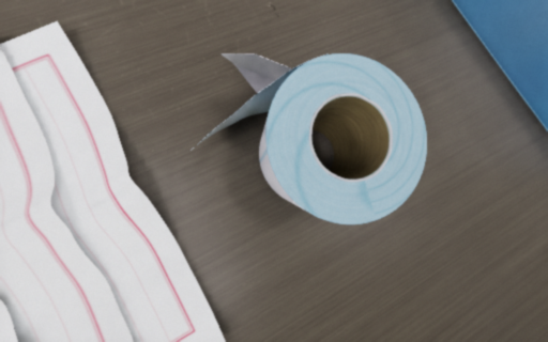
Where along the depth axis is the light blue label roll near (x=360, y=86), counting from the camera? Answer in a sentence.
The depth is 8.9 cm.
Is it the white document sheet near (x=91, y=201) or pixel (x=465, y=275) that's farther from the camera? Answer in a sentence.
That would be pixel (x=465, y=275).
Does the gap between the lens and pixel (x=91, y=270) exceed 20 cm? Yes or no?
no
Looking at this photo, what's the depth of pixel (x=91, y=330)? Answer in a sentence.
I'd estimate 11.5 cm.
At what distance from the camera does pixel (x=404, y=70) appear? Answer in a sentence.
The depth is 16.5 cm.
